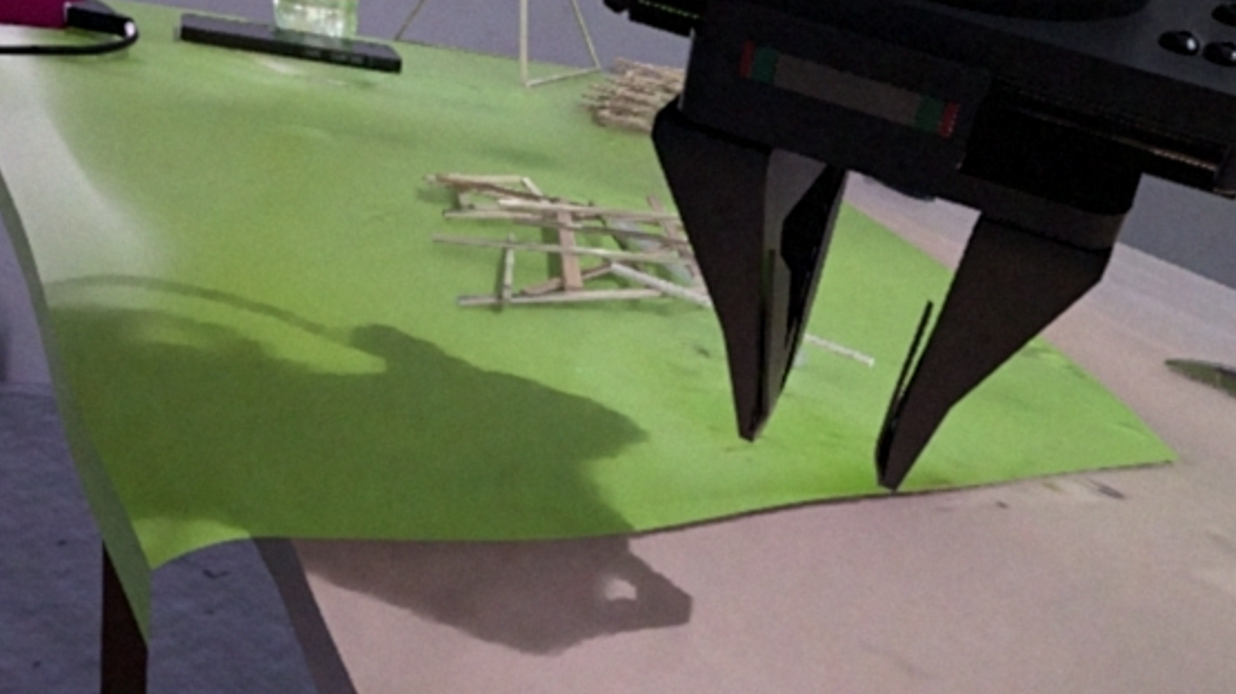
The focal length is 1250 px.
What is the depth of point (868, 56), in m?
0.181
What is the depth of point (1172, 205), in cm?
155.2
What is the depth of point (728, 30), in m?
0.187
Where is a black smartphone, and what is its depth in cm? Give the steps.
Location: (336, 47)
Endpoints: (180, 26), (402, 60)
Size in the image = √((402 − 180)² + (60 − 26)²) = 225 px
True size ≈ 16.1 cm
Depth = focal length × true size / size in the image = 1250 × 16.1 / 225 = 89.4 cm
